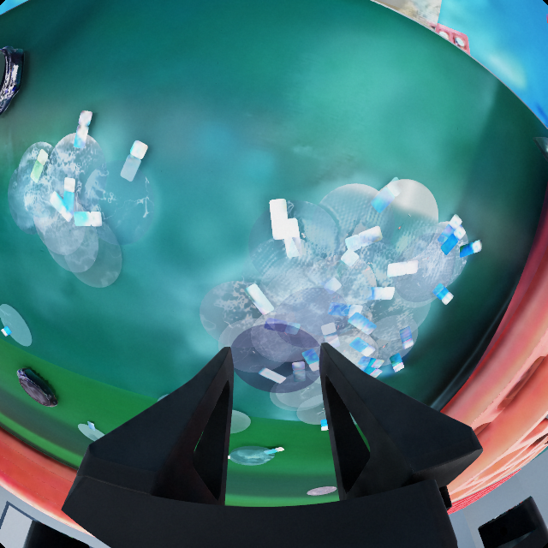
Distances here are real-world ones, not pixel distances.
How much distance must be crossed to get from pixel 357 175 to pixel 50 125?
16.7 cm

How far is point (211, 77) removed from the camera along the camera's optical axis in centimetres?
9.2

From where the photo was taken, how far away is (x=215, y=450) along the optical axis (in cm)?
8.1

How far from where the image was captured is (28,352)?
0.527 ft

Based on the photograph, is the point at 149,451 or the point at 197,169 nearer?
the point at 149,451

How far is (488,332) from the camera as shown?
0.543ft

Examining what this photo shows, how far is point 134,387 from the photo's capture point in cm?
17.3

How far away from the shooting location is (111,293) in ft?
0.448

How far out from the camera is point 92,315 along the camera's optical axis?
0.143 metres

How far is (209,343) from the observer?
0.504 ft

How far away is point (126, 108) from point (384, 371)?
226mm

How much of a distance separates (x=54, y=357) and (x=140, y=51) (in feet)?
0.750

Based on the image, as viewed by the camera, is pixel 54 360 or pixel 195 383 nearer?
pixel 195 383

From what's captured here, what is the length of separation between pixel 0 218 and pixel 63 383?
6.19 inches

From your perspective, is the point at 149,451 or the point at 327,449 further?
the point at 327,449

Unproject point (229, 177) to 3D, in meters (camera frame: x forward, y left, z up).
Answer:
(0.113, 0.020, 0.043)

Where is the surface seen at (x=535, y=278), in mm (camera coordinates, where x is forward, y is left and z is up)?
(108, -164, -3)
